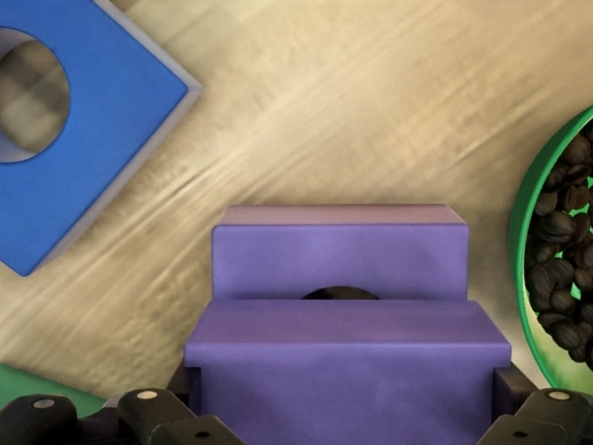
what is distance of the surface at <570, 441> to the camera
131 millimeters.
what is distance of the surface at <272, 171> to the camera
254 millimeters.
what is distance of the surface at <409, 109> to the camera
250 millimeters.
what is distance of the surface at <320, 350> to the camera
173 millimeters.
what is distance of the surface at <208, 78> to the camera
249 millimeters.
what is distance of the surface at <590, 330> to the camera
240 millimeters.
